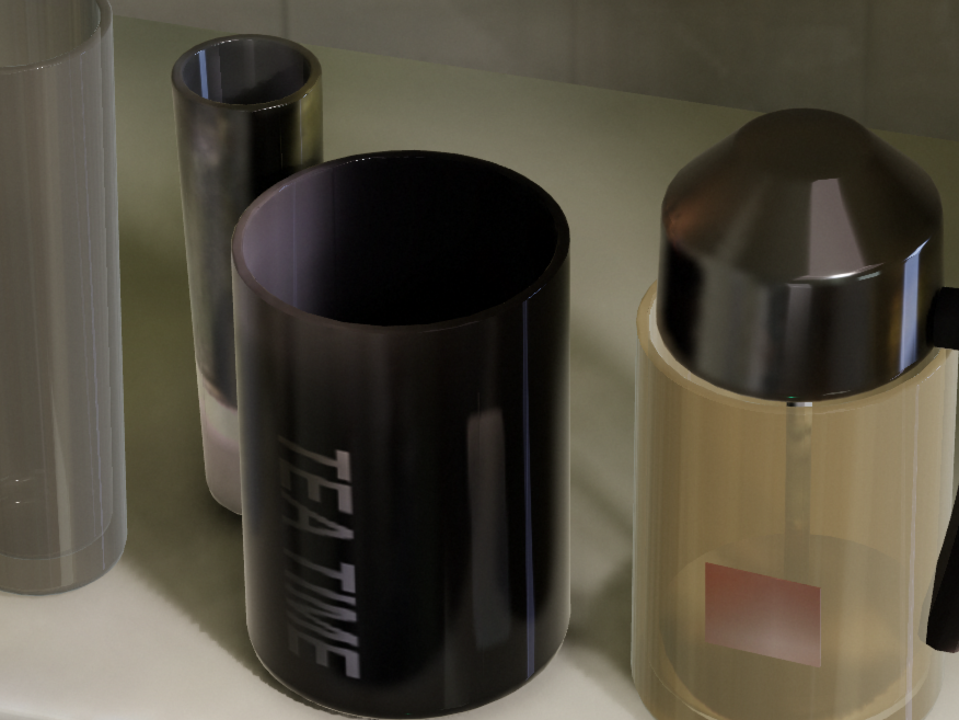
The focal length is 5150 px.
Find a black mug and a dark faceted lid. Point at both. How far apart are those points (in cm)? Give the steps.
Black mug: pixel (442, 498), depth ≈ 116.4 cm
Dark faceted lid: pixel (761, 244), depth ≈ 111.3 cm
Offset in the image plane ≈ 8.7 cm
Depth offset = 116.4 − 111.3 = 5.1 cm
Distance = √(offset in the image plane² + depth offset²) = √(8.7² + 5.1²) = 10.1 cm
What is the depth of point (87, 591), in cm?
124.9
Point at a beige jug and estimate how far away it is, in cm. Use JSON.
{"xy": [773, 544], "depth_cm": 114.4}
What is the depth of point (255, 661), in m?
1.23
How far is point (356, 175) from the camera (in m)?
1.20
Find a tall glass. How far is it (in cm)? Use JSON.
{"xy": [10, 196], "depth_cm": 117.3}
